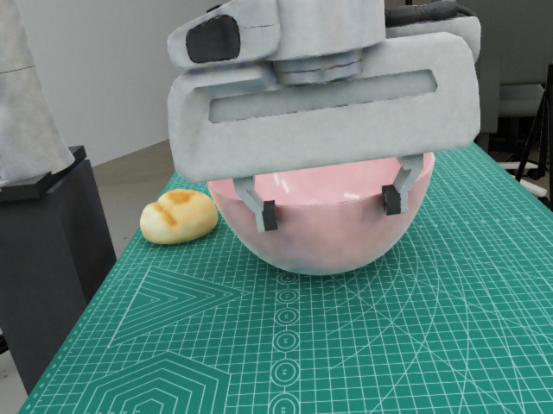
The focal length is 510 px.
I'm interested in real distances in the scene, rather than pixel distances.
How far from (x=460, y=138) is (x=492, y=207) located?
9.75 inches

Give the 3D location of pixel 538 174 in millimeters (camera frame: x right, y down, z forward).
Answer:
(955, -118, 1841)

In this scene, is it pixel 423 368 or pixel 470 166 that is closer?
pixel 423 368

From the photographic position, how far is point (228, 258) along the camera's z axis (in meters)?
0.50

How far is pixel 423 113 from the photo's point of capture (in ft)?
1.05

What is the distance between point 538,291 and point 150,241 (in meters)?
0.37

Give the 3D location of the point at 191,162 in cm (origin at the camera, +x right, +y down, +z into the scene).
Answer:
(-5.5, -2.9, 32.9)

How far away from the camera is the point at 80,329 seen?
419mm

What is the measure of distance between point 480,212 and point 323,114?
0.29 meters

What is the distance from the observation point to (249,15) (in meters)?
0.28

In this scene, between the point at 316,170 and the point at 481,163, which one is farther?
the point at 481,163

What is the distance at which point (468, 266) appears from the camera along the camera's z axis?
0.44 m

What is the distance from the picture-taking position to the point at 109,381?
35.7 cm

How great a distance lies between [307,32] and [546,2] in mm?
1890

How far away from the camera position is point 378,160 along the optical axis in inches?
20.56

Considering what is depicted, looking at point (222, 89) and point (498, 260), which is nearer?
point (222, 89)

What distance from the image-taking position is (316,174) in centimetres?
55.2
